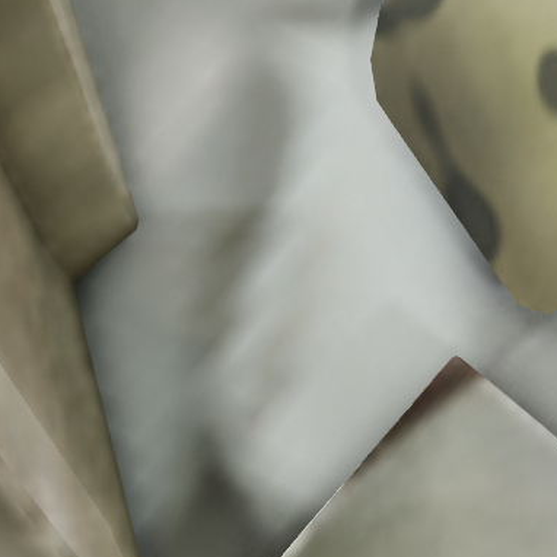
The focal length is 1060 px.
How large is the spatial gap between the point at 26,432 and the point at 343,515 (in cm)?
4.8

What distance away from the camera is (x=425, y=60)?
0.159 metres

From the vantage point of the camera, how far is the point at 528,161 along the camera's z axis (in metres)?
0.154

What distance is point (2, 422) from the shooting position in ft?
0.329

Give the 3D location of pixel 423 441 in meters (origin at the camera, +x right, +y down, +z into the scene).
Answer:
(0.019, 0.021, 0.141)

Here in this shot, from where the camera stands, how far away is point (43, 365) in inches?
5.03

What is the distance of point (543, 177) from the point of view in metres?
0.153

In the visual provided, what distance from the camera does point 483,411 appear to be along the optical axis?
141 millimetres

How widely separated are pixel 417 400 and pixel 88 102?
5.9cm

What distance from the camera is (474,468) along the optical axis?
141 millimetres

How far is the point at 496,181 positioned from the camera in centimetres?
15.5

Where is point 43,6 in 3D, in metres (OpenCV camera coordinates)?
(-0.027, -0.032, 0.123)

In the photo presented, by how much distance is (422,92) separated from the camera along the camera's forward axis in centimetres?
15.8

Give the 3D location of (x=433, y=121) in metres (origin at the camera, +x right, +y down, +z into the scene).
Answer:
(0.023, -0.024, 0.158)

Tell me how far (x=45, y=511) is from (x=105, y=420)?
5.4 cm

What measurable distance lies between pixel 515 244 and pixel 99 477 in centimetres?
6.6

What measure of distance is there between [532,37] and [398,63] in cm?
2.1
